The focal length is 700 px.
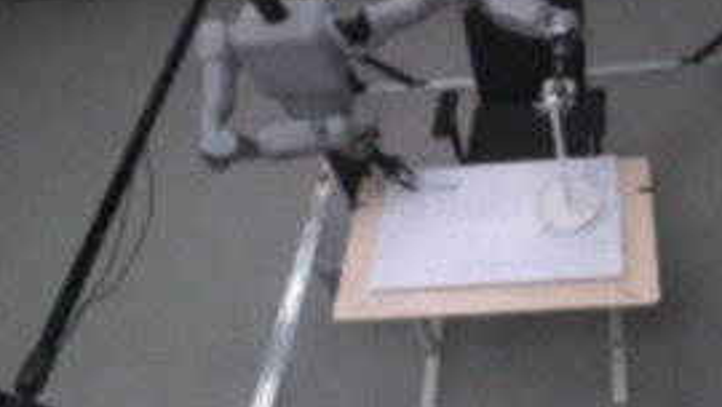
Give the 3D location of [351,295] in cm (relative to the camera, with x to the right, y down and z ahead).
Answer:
(-2.2, 28.8, 226.2)

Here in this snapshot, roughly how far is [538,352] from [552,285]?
629mm

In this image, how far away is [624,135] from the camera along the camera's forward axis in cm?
318.2

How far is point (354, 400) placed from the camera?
2708mm

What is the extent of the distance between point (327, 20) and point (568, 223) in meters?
0.92

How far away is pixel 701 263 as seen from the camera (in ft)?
8.51

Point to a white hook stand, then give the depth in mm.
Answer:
[576,212], 2161 mm

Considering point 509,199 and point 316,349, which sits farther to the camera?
point 316,349

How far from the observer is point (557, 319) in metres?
2.65

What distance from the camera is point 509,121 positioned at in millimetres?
2846

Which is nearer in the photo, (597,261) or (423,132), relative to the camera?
(597,261)

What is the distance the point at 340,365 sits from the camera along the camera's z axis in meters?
2.83

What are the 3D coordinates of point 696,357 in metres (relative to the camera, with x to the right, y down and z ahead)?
(1.214, 0.547, 2.341)

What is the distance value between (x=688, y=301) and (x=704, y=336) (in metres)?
0.17

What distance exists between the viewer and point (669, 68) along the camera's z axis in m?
3.35

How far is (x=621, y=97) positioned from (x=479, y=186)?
138.0cm

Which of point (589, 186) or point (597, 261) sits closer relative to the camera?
point (597, 261)

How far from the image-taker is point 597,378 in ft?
7.95
